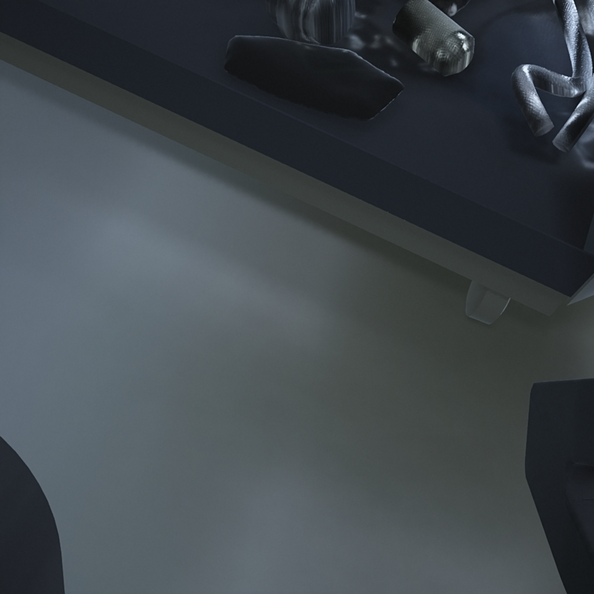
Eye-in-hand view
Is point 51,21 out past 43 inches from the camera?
no
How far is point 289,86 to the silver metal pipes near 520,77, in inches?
6.9 inches
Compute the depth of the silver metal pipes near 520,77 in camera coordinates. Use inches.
20.9 inches
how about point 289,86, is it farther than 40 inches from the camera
no
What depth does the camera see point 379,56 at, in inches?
23.5 inches
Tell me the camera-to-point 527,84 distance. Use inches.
20.8 inches
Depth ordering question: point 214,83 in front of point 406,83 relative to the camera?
yes
